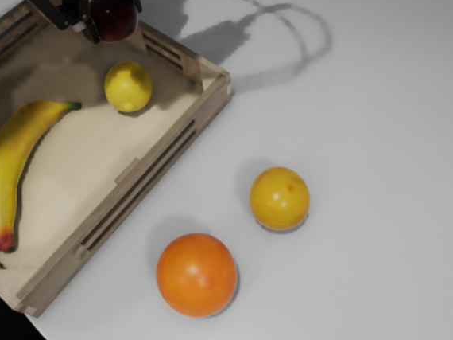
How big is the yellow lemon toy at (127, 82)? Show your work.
True size: about 5.9 cm
Edge pixels: (127, 60), (127, 112)
Apparent size = 112 - 60 = 52 px
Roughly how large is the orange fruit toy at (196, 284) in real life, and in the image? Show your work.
True size: about 7.0 cm
Edge pixels: (196, 232), (196, 317)
Apparent size = 317 - 232 = 85 px
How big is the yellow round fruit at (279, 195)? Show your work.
True size: about 6.0 cm
Edge pixels: (279, 166), (279, 230)
Apparent size = 230 - 166 = 64 px
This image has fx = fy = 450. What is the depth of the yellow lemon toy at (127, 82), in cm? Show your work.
Depth = focal length * true size / apparent size = 450 * 5.9 / 52 = 51.1 cm
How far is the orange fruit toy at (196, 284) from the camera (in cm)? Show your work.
Depth = focal length * true size / apparent size = 450 * 7.0 / 85 = 37.1 cm
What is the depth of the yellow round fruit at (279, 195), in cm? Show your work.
Depth = focal length * true size / apparent size = 450 * 6.0 / 64 = 42.2 cm
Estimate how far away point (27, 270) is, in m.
0.391
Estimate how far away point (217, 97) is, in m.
0.500
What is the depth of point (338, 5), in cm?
61.8
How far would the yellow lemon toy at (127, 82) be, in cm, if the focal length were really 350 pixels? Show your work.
Depth = focal length * true size / apparent size = 350 * 5.9 / 52 = 39.7 cm
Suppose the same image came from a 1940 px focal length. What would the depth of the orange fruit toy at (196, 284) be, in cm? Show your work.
Depth = focal length * true size / apparent size = 1940 * 7.0 / 85 = 159.8 cm
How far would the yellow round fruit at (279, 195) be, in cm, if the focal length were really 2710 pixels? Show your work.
Depth = focal length * true size / apparent size = 2710 * 6.0 / 64 = 254.1 cm
